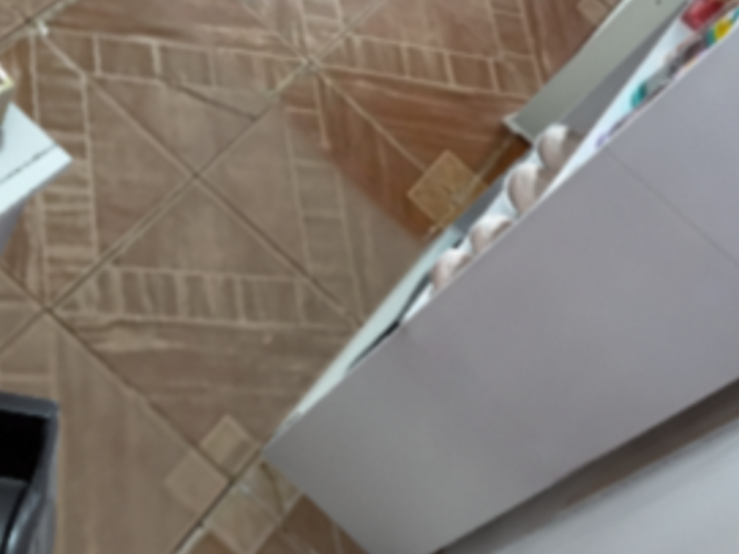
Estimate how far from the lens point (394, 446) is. 5.7ft
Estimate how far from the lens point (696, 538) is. 4.2ft
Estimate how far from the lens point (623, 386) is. 4.8ft
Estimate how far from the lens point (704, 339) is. 4.5ft
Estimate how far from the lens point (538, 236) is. 4.6ft
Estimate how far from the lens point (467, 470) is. 5.6ft
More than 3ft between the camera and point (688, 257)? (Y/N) Y
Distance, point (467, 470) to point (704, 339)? 1.5ft
